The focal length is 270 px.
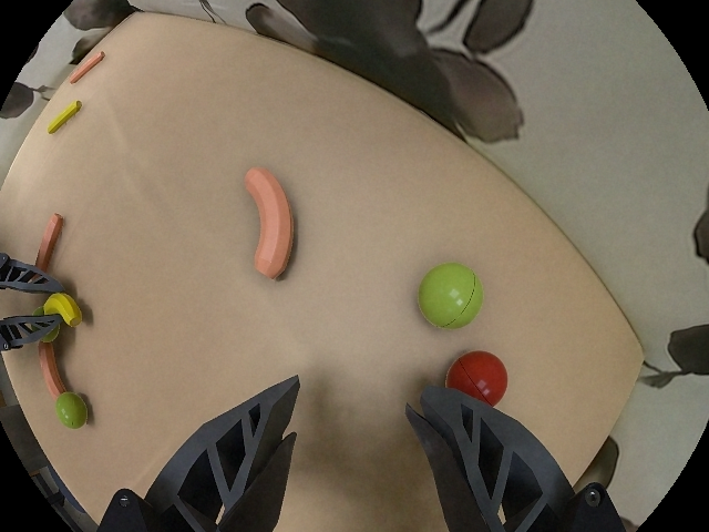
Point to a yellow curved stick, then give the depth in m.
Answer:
[65, 307], 0.117 m

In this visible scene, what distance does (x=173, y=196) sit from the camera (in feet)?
0.508

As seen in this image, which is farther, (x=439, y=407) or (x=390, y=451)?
(x=390, y=451)

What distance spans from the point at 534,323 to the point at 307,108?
0.213 metres

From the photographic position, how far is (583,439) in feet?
0.424

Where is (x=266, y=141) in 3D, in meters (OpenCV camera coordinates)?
(-0.060, -0.084, 0.160)

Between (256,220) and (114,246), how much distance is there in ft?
0.429

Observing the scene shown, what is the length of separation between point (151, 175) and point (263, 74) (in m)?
0.121

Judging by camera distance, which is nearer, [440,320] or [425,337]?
[440,320]

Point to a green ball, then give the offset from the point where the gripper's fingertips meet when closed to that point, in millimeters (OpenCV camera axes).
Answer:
(441, 295), offset (38, -34, 30)

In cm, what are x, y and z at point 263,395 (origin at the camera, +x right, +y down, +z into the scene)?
(-2.9, 4.0, 7.3)

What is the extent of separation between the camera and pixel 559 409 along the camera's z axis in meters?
0.135

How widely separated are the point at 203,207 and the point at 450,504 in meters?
0.191

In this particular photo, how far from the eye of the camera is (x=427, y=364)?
0.141 metres

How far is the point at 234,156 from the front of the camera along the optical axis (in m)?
0.159

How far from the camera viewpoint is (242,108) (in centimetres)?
16.5

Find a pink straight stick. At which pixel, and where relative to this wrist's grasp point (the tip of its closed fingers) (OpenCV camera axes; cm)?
[54, 228], offset (-30.0, -8.4, 5.6)

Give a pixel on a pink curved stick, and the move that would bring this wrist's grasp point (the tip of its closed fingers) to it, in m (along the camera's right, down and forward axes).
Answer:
[274, 265], offset (-0.043, -0.047, 0.048)

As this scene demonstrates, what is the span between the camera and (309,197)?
0.154m

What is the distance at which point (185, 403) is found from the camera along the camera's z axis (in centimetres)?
13.5

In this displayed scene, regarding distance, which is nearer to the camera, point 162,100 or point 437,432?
point 437,432
